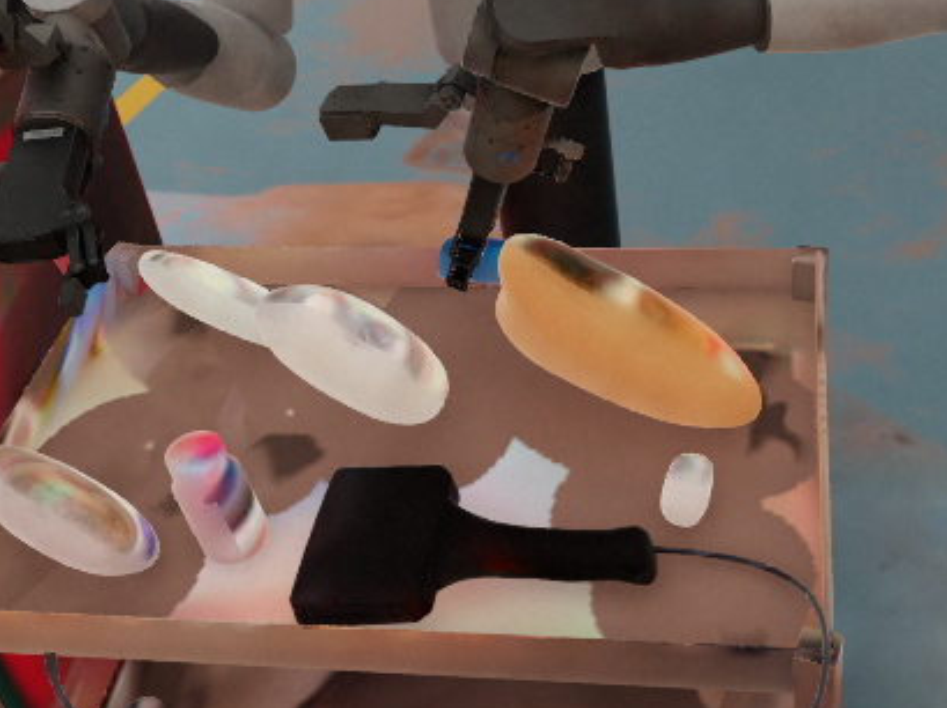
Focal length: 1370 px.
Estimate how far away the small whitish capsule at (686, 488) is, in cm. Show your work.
True size ~ 5.1 cm
Edges: (678, 524), (696, 453)
Size in pixels = sqrt((696 - 678)**2 + (524 - 453)**2) = 73 px
Distance from the camera = focal length * true size / size in pixels = 1370 * 5.1 / 73 = 95.7 cm
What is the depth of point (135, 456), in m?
1.085
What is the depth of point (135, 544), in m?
0.936
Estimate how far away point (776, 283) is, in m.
1.172
